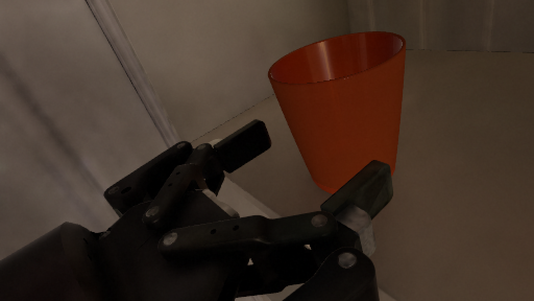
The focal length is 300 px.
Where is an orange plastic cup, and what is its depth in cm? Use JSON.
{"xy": [339, 117], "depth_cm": 15.0}
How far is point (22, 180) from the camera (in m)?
0.39
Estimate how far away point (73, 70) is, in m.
0.40
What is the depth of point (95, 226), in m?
0.47
